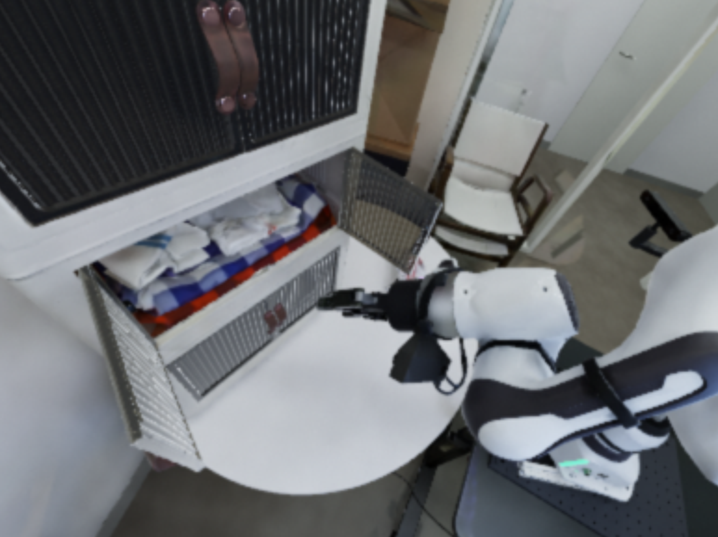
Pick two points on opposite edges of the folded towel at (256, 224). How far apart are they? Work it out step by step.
True size ≈ 16.4 cm
Edges: (221, 248), (289, 204)
Apparent size = √((289 - 221)² + (248 - 204)²) = 81 px
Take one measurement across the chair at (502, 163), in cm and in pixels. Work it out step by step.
True size ≈ 67.9 cm
Edges: (469, 233), (525, 117)
Apparent size = √((525 - 469)² + (233 - 117)²) = 129 px
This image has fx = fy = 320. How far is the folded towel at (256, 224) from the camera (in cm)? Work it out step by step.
Depth = focal length × true size / apparent size = 320 × 16.4 / 81 = 64.8 cm
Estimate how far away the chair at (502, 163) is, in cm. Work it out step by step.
Depth = focal length × true size / apparent size = 320 × 67.9 / 129 = 168.4 cm
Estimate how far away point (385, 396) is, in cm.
80.3
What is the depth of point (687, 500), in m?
0.761
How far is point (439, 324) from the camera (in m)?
0.395
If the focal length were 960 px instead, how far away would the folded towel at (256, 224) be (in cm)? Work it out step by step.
Depth = focal length × true size / apparent size = 960 × 16.4 / 81 = 194.4 cm
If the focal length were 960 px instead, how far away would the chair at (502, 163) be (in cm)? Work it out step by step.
Depth = focal length × true size / apparent size = 960 × 67.9 / 129 = 505.3 cm
